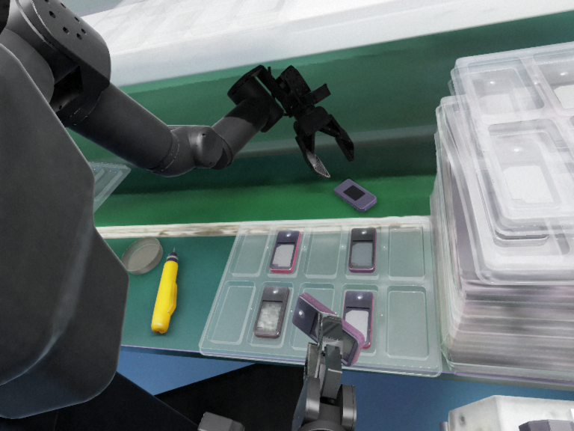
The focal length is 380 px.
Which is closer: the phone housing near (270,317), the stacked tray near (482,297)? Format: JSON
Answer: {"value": "stacked tray"}
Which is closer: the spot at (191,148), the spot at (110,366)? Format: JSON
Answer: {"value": "spot at (110,366)"}
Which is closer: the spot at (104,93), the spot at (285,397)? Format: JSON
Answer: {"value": "spot at (104,93)"}
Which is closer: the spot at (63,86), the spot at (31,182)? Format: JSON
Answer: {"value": "spot at (31,182)"}
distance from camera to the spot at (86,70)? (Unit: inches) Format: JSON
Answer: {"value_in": 17.3}
